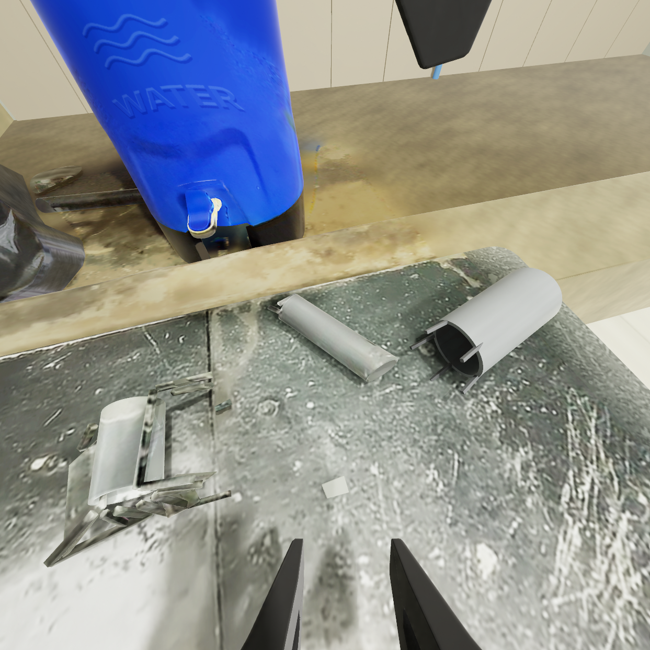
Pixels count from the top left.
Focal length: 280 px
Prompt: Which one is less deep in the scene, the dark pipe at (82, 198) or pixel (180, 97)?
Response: pixel (180, 97)

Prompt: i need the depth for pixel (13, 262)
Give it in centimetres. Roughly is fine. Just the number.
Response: 37

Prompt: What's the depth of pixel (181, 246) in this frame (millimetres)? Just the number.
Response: 442

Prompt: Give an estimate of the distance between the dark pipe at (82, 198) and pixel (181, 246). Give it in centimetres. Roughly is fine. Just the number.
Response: 32

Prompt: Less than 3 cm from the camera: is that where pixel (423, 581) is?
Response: No.

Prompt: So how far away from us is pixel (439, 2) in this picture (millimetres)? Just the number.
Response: 74

